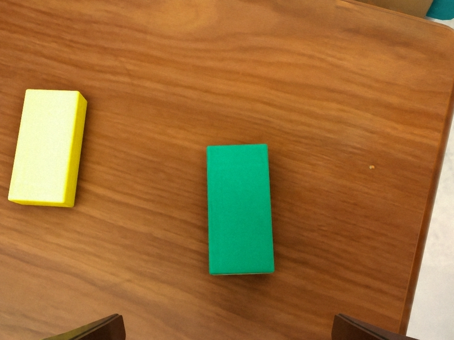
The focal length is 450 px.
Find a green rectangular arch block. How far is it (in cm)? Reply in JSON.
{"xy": [233, 234], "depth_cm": 20.4}
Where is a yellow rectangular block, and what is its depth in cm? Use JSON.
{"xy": [43, 143], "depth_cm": 23.1}
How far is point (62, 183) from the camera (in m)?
0.226
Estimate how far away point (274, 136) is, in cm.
24.6
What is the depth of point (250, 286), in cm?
22.8
